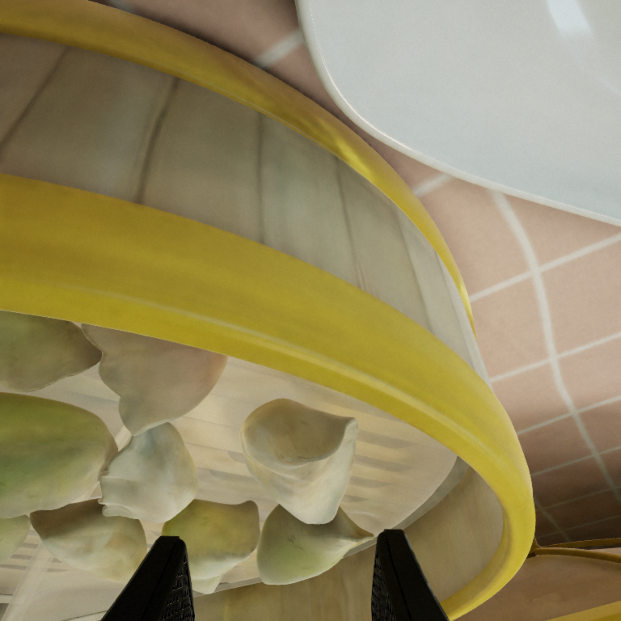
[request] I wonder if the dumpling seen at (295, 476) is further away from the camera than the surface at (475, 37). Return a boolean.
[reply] true
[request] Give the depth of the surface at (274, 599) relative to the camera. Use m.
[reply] about 0.24 meters
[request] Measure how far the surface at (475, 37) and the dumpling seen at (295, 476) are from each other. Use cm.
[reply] about 10 centimeters
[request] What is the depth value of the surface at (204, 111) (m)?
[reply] about 0.09 meters
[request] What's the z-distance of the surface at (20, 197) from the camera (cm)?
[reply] about 6 centimeters
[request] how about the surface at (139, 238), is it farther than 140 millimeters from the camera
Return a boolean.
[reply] false
